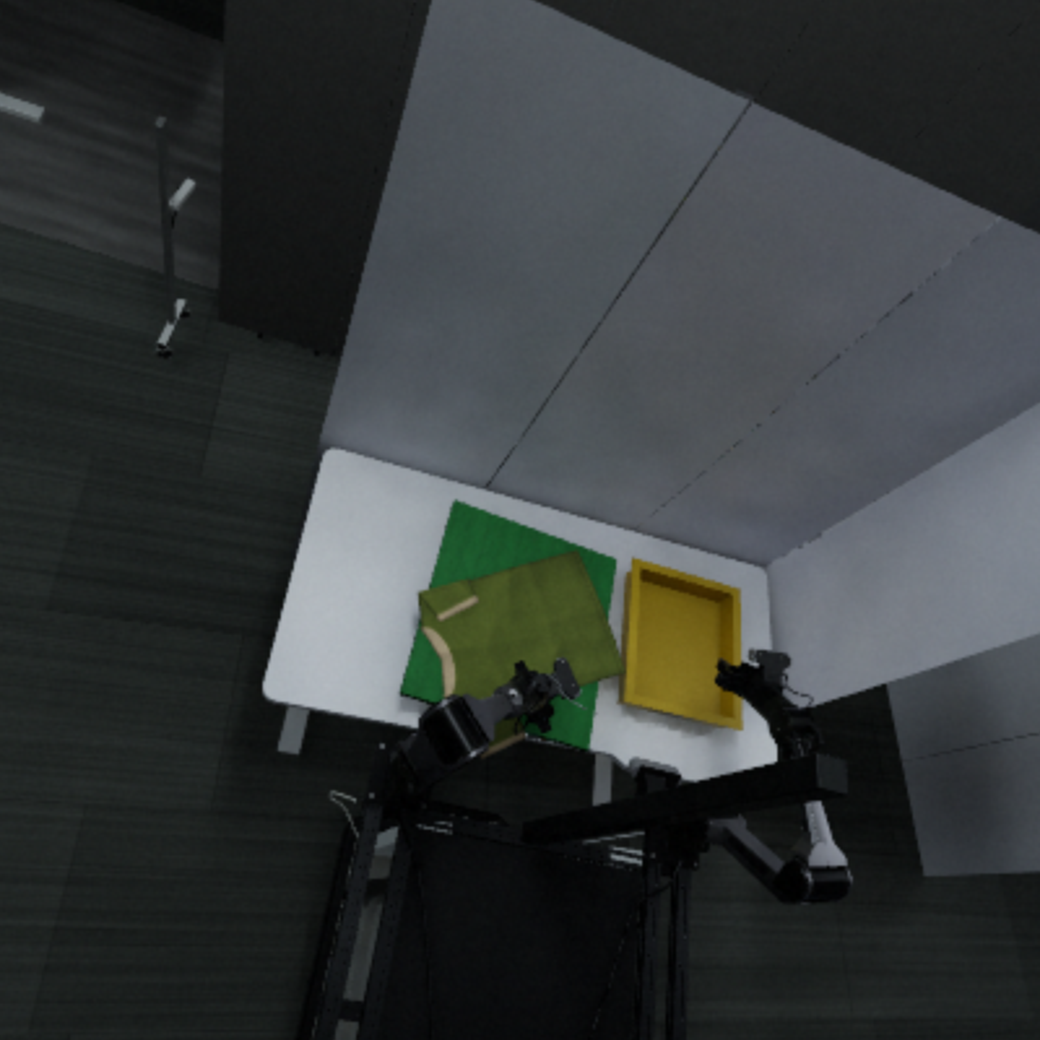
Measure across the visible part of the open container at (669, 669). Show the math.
Actual size ≈ 35.7 cm
Edges: (679, 717), (688, 574)
Size in the image = √((688 - 679)² + (717 - 574)²) = 143 px
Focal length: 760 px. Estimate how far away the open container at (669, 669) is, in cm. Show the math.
Distance from the camera = focal length · actual size / size in the image = 760 · 35.7 / 143 = 189.7 cm
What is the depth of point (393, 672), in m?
1.592
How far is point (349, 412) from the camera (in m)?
1.639
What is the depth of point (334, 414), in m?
1.654
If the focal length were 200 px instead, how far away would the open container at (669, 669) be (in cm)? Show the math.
Distance from the camera = focal length · actual size / size in the image = 200 · 35.7 / 143 = 49.9 cm
